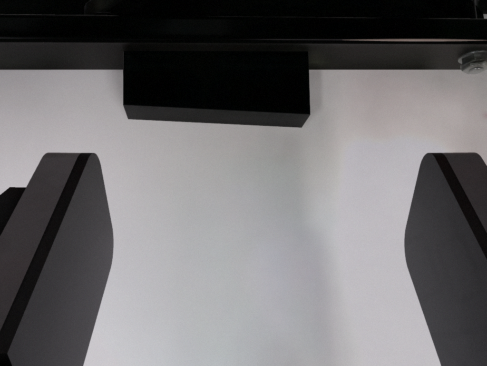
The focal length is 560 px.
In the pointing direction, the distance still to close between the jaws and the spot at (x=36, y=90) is 26.0 centimeters.
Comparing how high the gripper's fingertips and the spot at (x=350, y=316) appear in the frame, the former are higher.
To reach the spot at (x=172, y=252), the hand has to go left.
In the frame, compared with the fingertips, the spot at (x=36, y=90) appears higher.
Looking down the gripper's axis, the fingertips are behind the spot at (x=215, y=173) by 22.9 centimeters.
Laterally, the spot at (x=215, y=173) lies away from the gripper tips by 2.1 centimeters left.
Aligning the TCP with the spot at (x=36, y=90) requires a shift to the left.
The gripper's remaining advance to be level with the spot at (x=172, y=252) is 18.9 centimeters.
